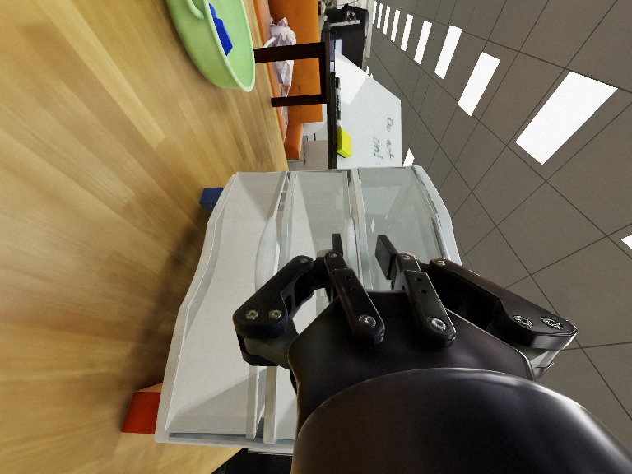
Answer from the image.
- The yellow eraser at <341, 151> vs the spot at pixel <136, 242>, which is nearer the lens?
- The spot at pixel <136, 242> is the nearer one.
- is the camera less than 0.31 m away from the spot at pixel <201, 443>
- yes
- How far is the dark brown small stand at <299, 53> from where the picture was taken? A rough figure will do.
- Around 0.46 m.
- Could you estimate how far the spot at pixel <146, 374> is from the camera? A rough figure will do.
- The camera is 0.19 m from the spot at pixel <146, 374>.
- Between the dark brown small stand at <299, 53> and the spot at pixel <484, 355>, how far is it? A rough figure will do.
- approx 0.64 m
- What is the Euclidean distance between the spot at pixel <439, 276> and the yellow eraser at <341, 151>? A rough figure will do.
- The distance is about 0.40 m.
